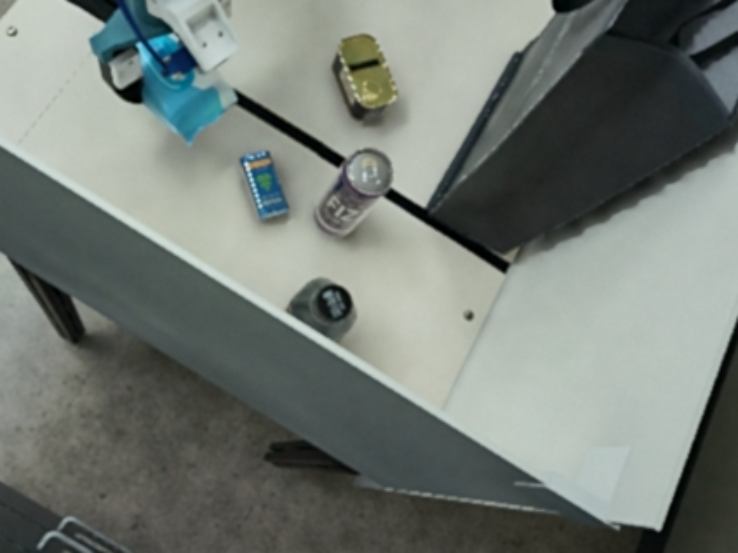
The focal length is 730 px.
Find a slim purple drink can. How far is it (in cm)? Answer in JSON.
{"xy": [331, 218], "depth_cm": 86.2}
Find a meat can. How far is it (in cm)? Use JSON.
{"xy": [359, 94], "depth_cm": 92.0}
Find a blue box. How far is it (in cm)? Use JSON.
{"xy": [260, 186], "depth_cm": 89.1}
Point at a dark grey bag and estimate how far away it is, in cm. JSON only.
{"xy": [604, 119], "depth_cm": 67.5}
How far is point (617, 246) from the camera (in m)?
0.70
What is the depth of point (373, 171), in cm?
78.0
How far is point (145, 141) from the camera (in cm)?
89.8
